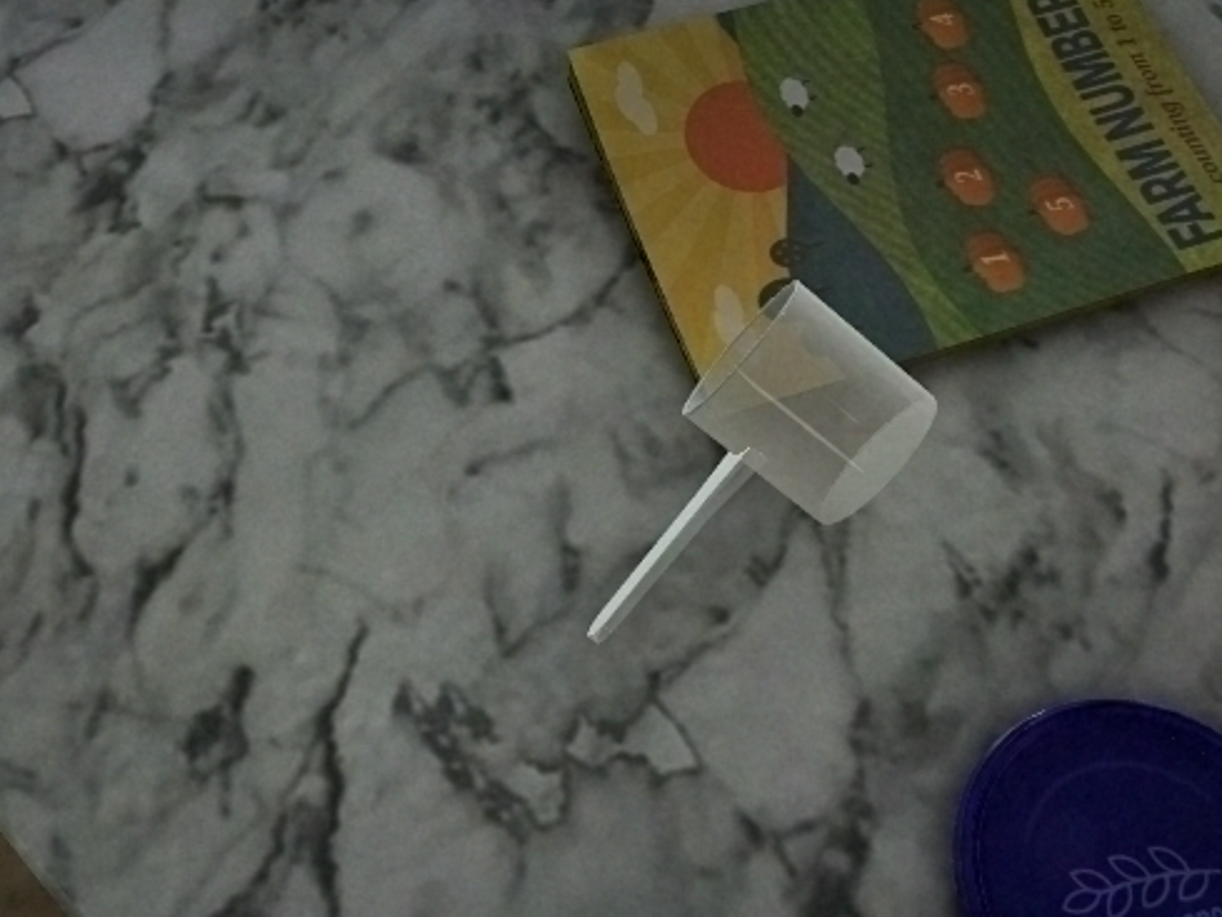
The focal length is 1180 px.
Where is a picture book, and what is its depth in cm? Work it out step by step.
Pixel: (983, 176)
Edge pixels: (632, 235), (1198, 94)
Apparent size = √((1198 − 632)² + (235 − 94)²) = 583 px
Actual size ≈ 19.1 cm
Depth = focal length × actual size / apparent size = 1180 × 19.1 / 583 = 38.7 cm
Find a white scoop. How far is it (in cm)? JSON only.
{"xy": [828, 428], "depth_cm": 29.0}
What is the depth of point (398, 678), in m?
0.311
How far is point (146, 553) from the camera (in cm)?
32.8
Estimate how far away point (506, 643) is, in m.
0.315
